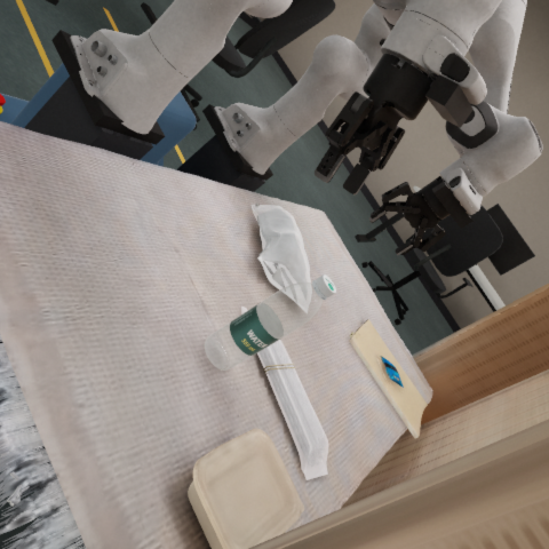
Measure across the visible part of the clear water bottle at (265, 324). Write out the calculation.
Real size ~ 6.1 cm
Endpoints: (253, 306), (276, 341)
Size in pixels = sqrt((276 - 253)**2 + (341 - 306)**2) = 42 px
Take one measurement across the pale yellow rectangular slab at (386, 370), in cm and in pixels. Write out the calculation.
Real size ~ 28.8 cm
Endpoints: (358, 328), (420, 421)
Size in pixels = sqrt((420 - 358)**2 + (421 - 328)**2) = 112 px
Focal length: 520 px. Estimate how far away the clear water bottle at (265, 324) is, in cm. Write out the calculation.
Distance from the camera = focal length * real size / size in pixels = 520 * 6.1 / 42 = 75.5 cm
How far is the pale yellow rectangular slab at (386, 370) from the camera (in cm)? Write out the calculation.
Distance from the camera = focal length * real size / size in pixels = 520 * 28.8 / 112 = 133.7 cm
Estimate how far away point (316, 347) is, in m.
1.14
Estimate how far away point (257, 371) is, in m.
0.89
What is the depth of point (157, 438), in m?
0.63
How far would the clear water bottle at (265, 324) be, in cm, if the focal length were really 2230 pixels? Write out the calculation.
Distance from the camera = focal length * real size / size in pixels = 2230 * 6.1 / 42 = 323.9 cm
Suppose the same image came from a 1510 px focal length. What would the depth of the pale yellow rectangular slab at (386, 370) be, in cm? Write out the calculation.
Distance from the camera = focal length * real size / size in pixels = 1510 * 28.8 / 112 = 388.3 cm
